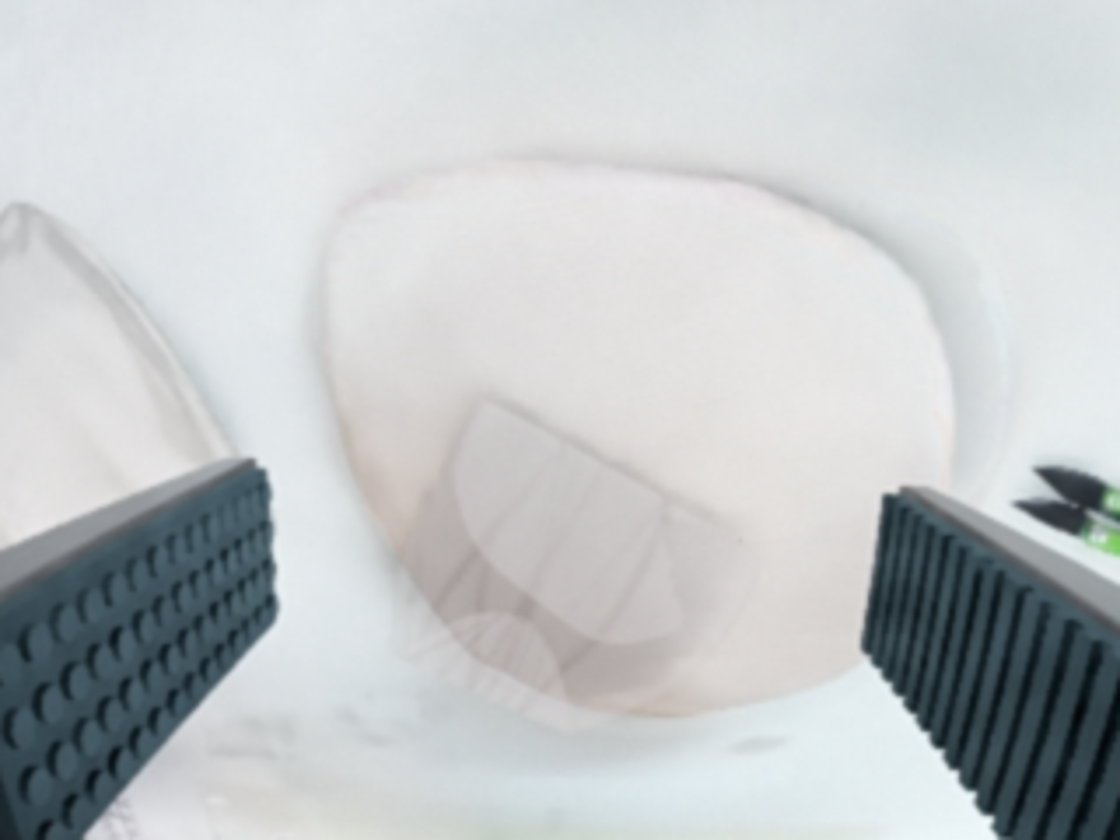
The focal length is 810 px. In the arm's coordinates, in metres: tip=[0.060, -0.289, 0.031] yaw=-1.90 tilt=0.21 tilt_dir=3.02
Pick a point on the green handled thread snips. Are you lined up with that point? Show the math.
Green handled thread snips: pixel (1051, 512)
Where the gripper would land: (566, 354)
Error right in the picture ≈ 0.167 m
Error up in the picture ≈ -0.046 m
Picture right, in the arm's axes = (cos(yaw), sin(yaw)) = (cos(-1.90), sin(-1.90)) = (-0.323, -0.946)
Picture up, in the arm's axes = (-sin(yaw), cos(yaw)) = (0.946, -0.323)
Move = error right × picture right + error up × picture up = 0.167 × (-0.323, -0.946) + (-0.046) × (0.946, -0.323) = (-0.097, -0.143) m
Goal = tip + move = (0.060, -0.289) + (-0.097, -0.143) = (-0.037, -0.432) m
Distance to move = √((-0.097)² + (-0.143)²) = 0.173 m
Lined up (within 0.02 m)? 0.173 ≥ 0.02, so no
